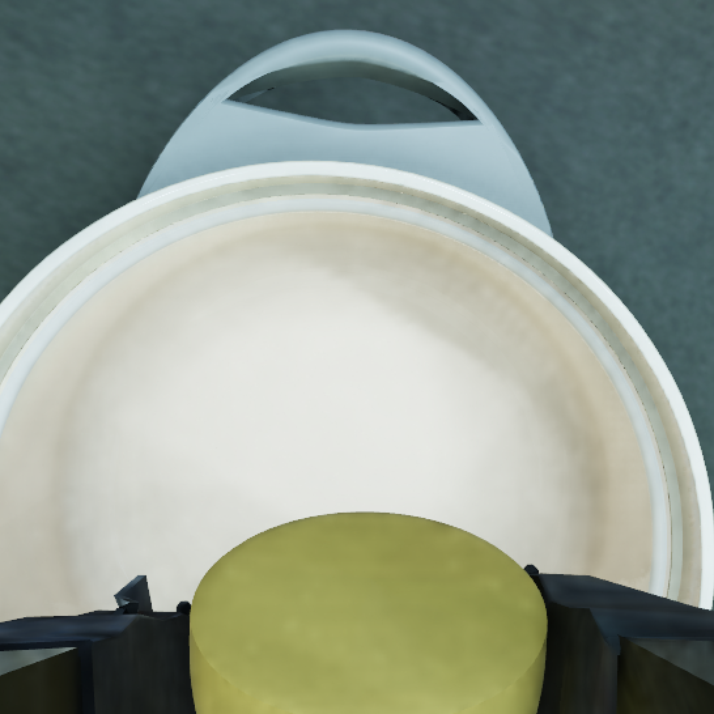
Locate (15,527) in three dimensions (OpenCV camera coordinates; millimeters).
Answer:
(-56, 28, 156)

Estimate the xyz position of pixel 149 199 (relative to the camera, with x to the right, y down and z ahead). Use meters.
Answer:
(-0.028, -0.021, 0.128)

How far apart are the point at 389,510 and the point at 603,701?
0.369ft

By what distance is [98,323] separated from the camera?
16.0 centimetres

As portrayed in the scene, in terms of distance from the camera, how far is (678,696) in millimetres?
62

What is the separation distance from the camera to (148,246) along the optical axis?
0.14 metres

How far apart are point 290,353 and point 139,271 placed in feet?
0.14

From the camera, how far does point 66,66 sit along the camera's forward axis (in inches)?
7.25

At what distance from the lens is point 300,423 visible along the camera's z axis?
185 millimetres

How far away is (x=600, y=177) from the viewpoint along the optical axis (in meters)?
0.18

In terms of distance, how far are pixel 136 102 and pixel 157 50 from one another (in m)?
0.01

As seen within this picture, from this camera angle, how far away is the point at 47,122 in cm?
18.5

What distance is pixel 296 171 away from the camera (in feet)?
0.42

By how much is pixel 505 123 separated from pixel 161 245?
0.254 ft

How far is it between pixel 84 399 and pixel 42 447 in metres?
0.02

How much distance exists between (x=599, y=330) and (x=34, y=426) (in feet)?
0.30

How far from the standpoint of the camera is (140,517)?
0.613 ft

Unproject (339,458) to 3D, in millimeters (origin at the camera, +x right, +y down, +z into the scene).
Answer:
(-3, 20, 185)
